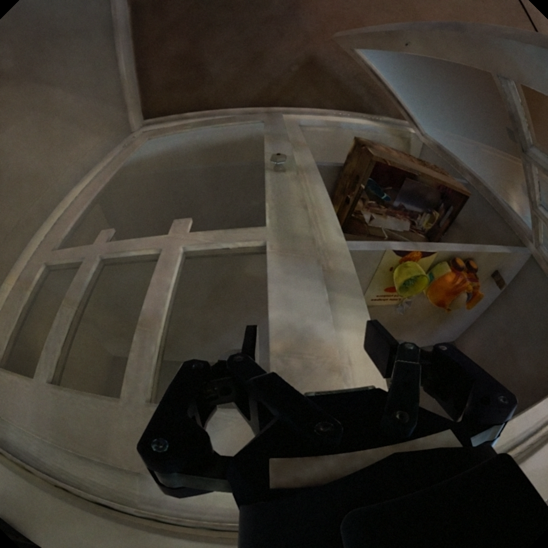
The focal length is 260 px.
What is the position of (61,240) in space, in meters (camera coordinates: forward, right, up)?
(0.344, -0.375, 0.059)

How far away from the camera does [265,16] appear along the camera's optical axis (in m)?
0.52

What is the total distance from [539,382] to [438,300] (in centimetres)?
37.4

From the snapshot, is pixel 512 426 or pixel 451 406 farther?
pixel 512 426

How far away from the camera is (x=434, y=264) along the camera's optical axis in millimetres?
388

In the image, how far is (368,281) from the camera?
415mm

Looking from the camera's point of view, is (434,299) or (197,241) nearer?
(197,241)

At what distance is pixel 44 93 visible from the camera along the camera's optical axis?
289 mm

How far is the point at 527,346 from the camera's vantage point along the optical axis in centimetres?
37.5

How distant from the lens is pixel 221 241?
29.9cm

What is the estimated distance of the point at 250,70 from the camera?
2.189ft

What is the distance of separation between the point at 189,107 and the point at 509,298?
1.14 meters

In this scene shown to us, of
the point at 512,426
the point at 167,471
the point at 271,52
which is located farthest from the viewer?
the point at 271,52

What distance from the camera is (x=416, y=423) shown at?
0.06m

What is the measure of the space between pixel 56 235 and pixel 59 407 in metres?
0.33

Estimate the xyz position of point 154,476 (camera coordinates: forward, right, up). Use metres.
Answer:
(0.062, -0.040, -0.068)

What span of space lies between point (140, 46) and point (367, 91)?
812 millimetres
